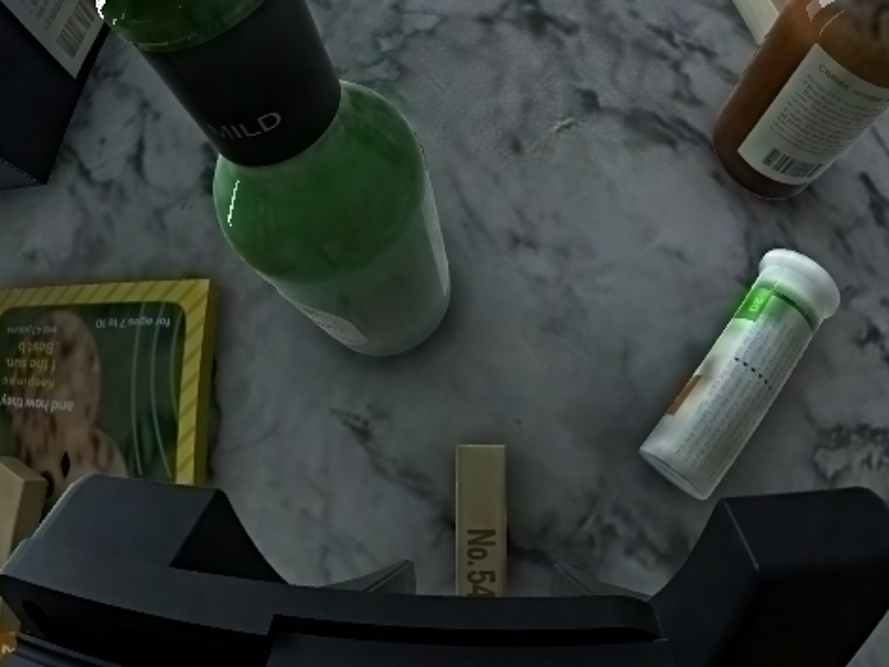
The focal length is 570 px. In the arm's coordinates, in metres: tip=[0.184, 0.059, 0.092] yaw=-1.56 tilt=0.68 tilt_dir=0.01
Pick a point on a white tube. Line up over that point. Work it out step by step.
White tube: pixel (712, 389)
Spot straight below the gripper: (483, 566)
Error right in the picture ≈ 0.073 m
Error up in the picture ≈ 0.055 m
Picture right, in the arm's axes = (cos(yaw), sin(yaw)) = (cos(-1.56), sin(-1.56)) = (0.011, -1.000)
Picture up, in the arm's axes = (-sin(yaw), cos(yaw)) = (1.000, 0.011)
Move = error right * picture right + error up * picture up = 0.073 * (0.011, -1.000) + 0.055 * (1.000, 0.011) = (0.056, -0.072) m
Goal = tip + move = (0.184, 0.059) + (0.056, -0.072) = (0.240, -0.013) m
Length of the move = sqrt(0.056^2 + (-0.072)^2) = 0.091 m
Lined up before moving (within 0.02 m)? 0.091 >= 0.02, so no
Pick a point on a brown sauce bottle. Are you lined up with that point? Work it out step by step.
Brown sauce bottle: pixel (805, 112)
Spot straight below the gripper: (483, 566)
Error right in the picture ≈ 0.104 m
Error up in the picture ≈ 0.141 m
Picture right, in the arm's axes = (cos(yaw), sin(yaw)) = (cos(-1.56), sin(-1.56)) = (0.011, -1.000)
Picture up, in the arm's axes = (-sin(yaw), cos(yaw)) = (1.000, 0.011)
Move = error right * picture right + error up * picture up = 0.104 * (0.011, -1.000) + 0.141 * (1.000, 0.011) = (0.142, -0.102) m
Goal = tip + move = (0.184, 0.059) + (0.142, -0.102) = (0.326, -0.043) m
Length of the move = sqrt(0.142^2 + (-0.102)^2) = 0.175 m
Lined up (within 0.02 m)? 0.175 >= 0.02, so no
